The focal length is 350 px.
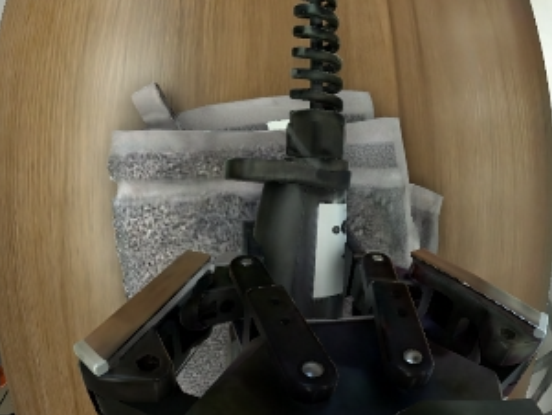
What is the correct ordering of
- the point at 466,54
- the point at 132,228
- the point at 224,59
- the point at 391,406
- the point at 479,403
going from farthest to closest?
the point at 466,54
the point at 224,59
the point at 132,228
the point at 391,406
the point at 479,403

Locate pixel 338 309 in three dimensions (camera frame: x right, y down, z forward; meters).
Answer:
(0.027, 0.043, 0.144)

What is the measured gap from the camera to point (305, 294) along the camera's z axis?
0.14 metres

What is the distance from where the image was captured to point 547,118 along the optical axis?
9.36 inches

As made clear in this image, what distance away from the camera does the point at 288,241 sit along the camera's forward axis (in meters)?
0.14

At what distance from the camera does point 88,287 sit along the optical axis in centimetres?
19.6

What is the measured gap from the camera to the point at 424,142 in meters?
0.22

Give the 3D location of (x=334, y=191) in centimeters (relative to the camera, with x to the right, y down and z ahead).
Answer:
(2.4, -0.6, 14.0)

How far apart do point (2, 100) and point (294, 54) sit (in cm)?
20.0

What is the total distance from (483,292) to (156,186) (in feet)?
0.53

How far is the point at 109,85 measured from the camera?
19.4 cm

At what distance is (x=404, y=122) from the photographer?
0.22m

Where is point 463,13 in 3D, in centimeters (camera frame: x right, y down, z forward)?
(15.1, -15.1, 22.4)

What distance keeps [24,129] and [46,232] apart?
71 millimetres

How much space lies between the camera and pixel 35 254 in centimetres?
19.1

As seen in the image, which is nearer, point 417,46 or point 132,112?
point 132,112

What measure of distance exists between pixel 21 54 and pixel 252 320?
0.771 feet

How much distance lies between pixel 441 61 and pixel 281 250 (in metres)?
0.19

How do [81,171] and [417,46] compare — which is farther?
[417,46]

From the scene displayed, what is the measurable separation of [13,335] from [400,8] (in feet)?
1.19

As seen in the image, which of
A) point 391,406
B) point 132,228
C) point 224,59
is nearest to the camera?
point 391,406

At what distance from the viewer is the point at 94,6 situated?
0.19 meters

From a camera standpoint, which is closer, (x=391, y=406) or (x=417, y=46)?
(x=391, y=406)
